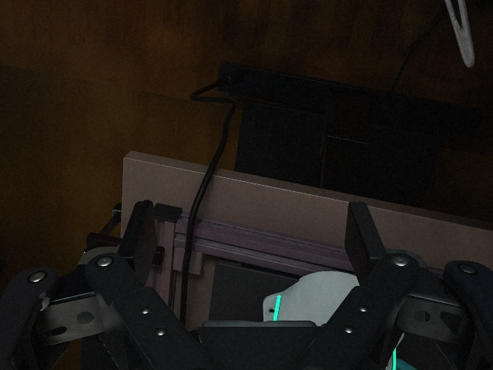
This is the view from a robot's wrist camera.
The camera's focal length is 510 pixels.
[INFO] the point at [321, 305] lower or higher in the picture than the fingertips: lower
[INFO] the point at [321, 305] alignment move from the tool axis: right by 8.7 centimeters; down by 30.6 centimeters
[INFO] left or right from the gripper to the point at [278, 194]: right
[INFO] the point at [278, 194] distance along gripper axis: 39.3 centimeters
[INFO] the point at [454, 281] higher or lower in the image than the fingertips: lower
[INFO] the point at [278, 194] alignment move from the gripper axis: right by 3.9 centimeters; down by 21.5 centimeters
